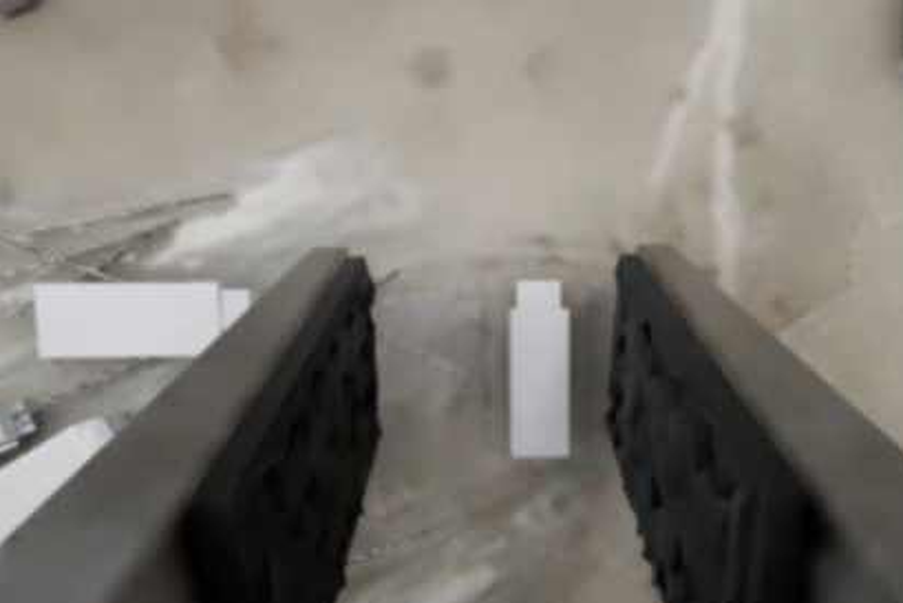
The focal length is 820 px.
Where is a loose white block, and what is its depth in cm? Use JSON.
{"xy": [535, 312], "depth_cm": 10.2}
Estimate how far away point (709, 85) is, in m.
0.109
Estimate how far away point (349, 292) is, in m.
0.078
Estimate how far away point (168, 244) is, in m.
0.109
